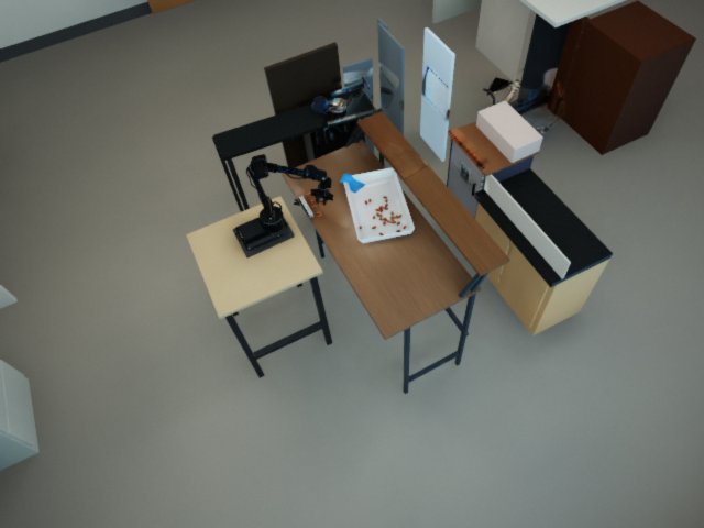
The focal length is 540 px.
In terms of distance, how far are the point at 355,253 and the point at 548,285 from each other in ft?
2.94

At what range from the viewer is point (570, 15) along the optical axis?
3.09 m

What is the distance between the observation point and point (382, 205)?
2395mm

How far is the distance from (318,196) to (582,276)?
4.113ft

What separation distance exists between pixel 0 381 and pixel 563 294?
2692mm

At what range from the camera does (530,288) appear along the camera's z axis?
8.485 ft

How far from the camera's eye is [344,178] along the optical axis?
245.1 cm

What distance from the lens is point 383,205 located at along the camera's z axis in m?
2.39

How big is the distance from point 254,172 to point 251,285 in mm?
486

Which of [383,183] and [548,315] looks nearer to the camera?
[383,183]

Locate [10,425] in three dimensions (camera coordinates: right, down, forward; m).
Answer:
(-1.567, 0.740, 2.472)

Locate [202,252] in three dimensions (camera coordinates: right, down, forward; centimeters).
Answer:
(-65.5, -5.1, 236.9)

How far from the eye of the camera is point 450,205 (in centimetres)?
221.8

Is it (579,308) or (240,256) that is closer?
(240,256)

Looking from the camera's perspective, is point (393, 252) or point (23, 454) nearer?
point (393, 252)

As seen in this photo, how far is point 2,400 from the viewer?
2499mm

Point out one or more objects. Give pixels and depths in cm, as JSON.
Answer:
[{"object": "white tray", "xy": [359, 195], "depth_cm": 243.7}]

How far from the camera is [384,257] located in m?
2.24
